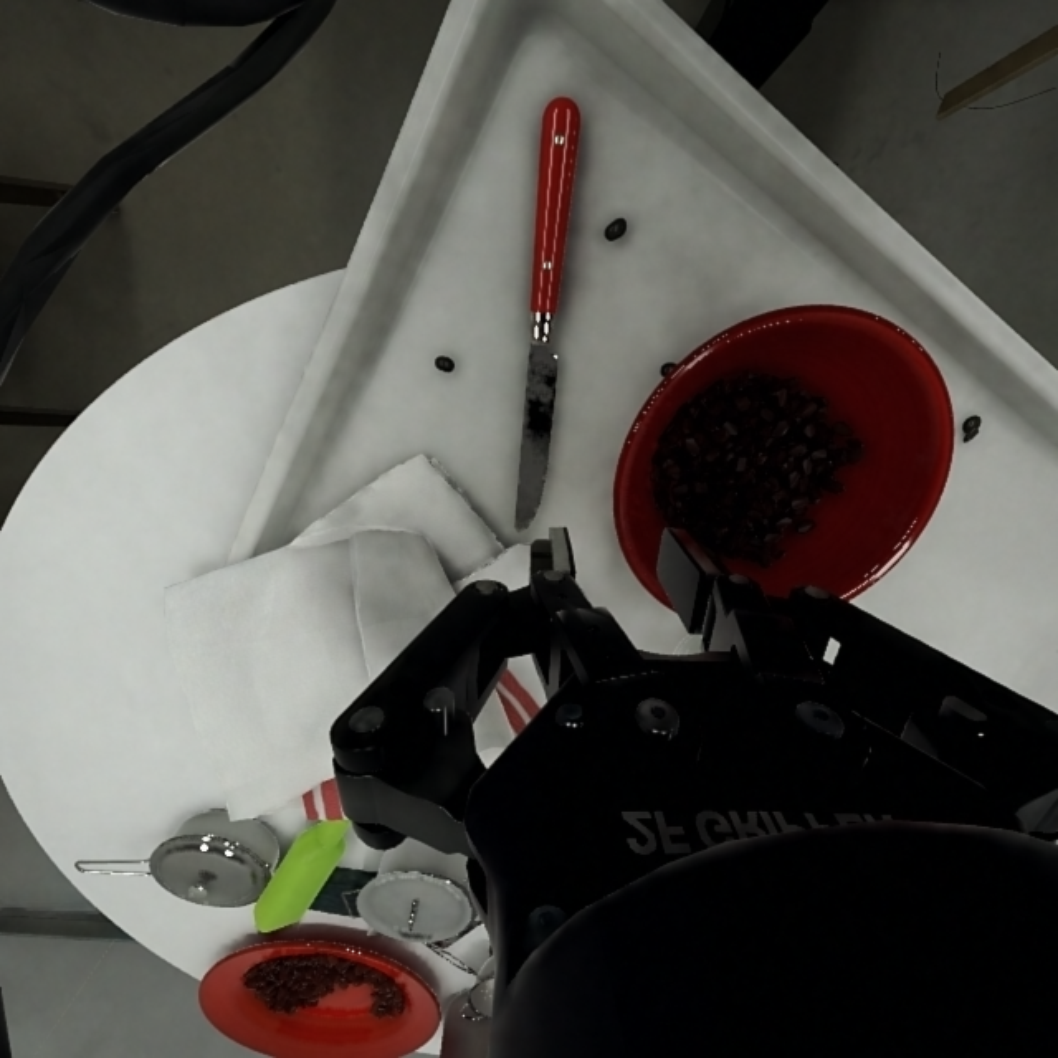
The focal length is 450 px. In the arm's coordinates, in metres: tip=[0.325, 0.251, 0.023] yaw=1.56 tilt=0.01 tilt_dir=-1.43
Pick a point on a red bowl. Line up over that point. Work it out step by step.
Red bowl: pixel (901, 445)
Spot straight below the gripper: (581, 472)
Error right in the picture ≈ 0.156 m
Error up in the picture ≈ 0.030 m
Picture right, in the arm's axes = (cos(yaw), sin(yaw)) = (cos(1.56), sin(1.56)) = (0.011, 1.000)
Picture up, in the arm's axes = (-sin(yaw), cos(yaw)) = (-1.000, 0.011)
Move = error right × picture right + error up × picture up = 0.156 × (0.011, 1.000) + 0.030 × (-1.000, 0.011) = (-0.028, 0.156) m
Target = tip + move = (0.325, 0.251) + (-0.028, 0.156) = (0.297, 0.407) m
Distance to move = √((-0.028)² + 0.156²) = 0.158 m
Lined up already (within 0.02 m)? 0.158 ≥ 0.02, so no
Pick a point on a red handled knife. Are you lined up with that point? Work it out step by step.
Red handled knife: pixel (551, 176)
Spot straight below the gripper: (581, 472)
Error right in the picture ≈ -0.025 m
Error up in the picture ≈ 0.143 m
Picture right, in the arm's axes = (cos(yaw), sin(yaw)) = (cos(1.56), sin(1.56)) = (0.011, 1.000)
Picture up, in the arm's axes = (-sin(yaw), cos(yaw)) = (-1.000, 0.011)
Move = error right × picture right + error up × picture up = -0.025 × (0.011, 1.000) + 0.143 × (-1.000, 0.011) = (-0.143, -0.023) m
Target = tip + move = (0.325, 0.251) + (-0.143, -0.023) = (0.182, 0.228) m
Distance to move = √((-0.143)² + (-0.023)²) = 0.145 m
Lined up (within 0.02 m)? 0.145 ≥ 0.02, so no
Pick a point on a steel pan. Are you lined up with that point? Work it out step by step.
Steel pan: pixel (265, 855)
Spot straight below the gripper: (581, 472)
Error right in the picture ≈ -0.251 m
Error up in the picture ≈ -0.346 m
Picture right, in the arm's axes = (cos(yaw), sin(yaw)) = (cos(1.56), sin(1.56)) = (0.011, 1.000)
Picture up, in the arm's axes = (-sin(yaw), cos(yaw)) = (-1.000, 0.011)
Move = error right × picture right + error up × picture up = -0.251 × (0.011, 1.000) + (-0.346) × (-1.000, 0.011) = (0.343, -0.255) m
Target = tip + move = (0.325, 0.251) + (0.343, -0.255) = (0.668, -0.004) m
Distance to move = √(0.343² + (-0.255)²) = 0.427 m
Lined up (within 0.02 m)? 0.427 ≥ 0.02, so no
